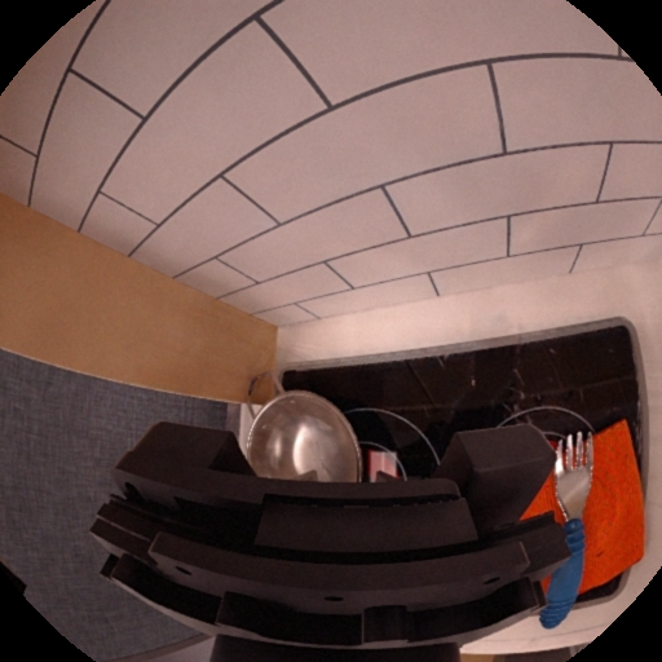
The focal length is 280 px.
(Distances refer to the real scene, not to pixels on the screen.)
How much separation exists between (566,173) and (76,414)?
36.5 centimetres

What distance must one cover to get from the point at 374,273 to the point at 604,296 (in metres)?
0.16

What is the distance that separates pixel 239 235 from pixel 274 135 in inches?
2.42

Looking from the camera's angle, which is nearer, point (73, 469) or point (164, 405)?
point (73, 469)

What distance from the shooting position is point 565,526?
86mm

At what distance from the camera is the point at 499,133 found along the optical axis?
0.212 feet

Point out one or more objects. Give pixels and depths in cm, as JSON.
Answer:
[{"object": "orange cloth", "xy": [609, 457], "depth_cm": 8.9}]

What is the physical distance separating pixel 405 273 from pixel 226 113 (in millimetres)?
127

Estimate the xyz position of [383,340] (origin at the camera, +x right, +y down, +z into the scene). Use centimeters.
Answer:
(3.8, 0.7, 19.9)

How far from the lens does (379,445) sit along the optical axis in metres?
0.17

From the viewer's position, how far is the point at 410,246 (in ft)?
0.44

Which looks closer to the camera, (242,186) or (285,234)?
(242,186)

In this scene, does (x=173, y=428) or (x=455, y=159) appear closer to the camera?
(x=173, y=428)

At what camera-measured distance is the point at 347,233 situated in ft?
0.41

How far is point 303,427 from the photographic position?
20.5 cm

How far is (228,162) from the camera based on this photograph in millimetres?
84

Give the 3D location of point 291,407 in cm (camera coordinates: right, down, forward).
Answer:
(-2.9, 5.7, 20.1)

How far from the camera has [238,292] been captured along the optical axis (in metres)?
0.19
